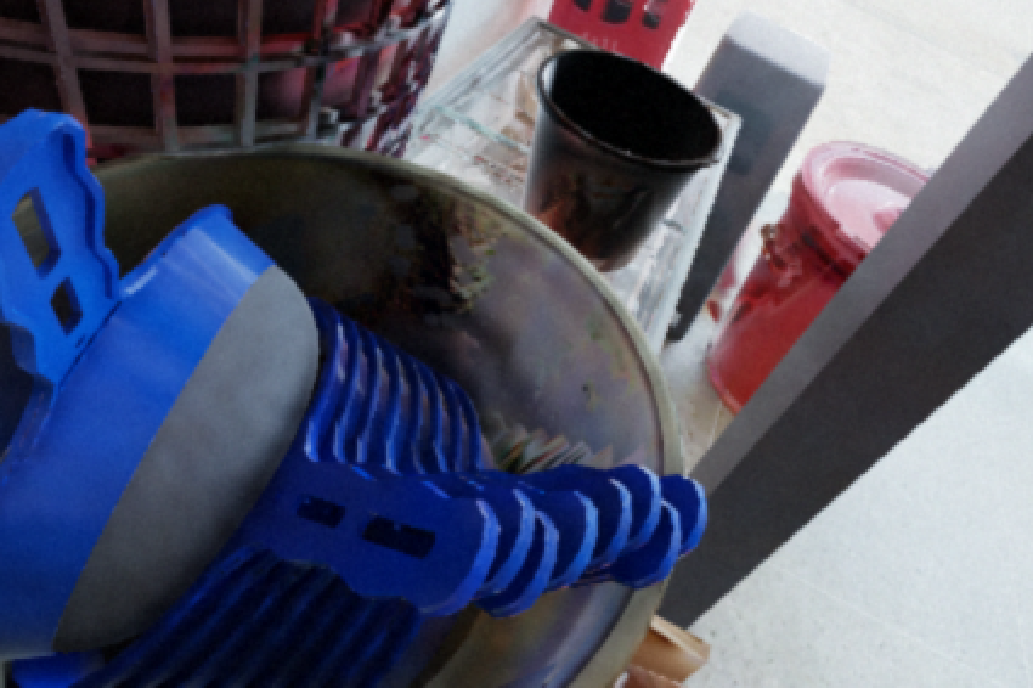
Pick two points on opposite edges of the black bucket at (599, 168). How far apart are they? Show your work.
Real size ≈ 21.8 cm
Edges: (535, 91), (674, 204)
Size in pixels = √((674 − 535)² + (204 − 91)²) = 179 px
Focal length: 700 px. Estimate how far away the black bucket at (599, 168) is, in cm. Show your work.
Depth = focal length × real size ÷ size in pixels = 700 × 21.8 ÷ 179 = 85.3 cm
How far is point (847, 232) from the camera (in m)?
1.371
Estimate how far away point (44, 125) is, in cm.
10.4
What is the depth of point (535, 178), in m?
0.881
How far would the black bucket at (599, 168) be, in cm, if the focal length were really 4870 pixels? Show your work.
Depth = focal length × real size ÷ size in pixels = 4870 × 21.8 ÷ 179 = 593.1 cm
